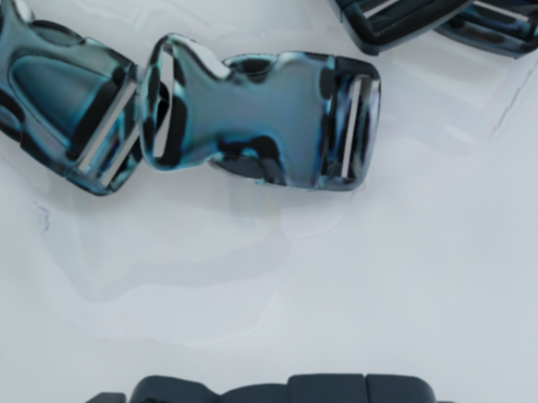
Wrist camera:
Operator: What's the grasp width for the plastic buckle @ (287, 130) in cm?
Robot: Just about 2.5 cm.
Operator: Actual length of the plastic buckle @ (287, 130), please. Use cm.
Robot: 4.8 cm.
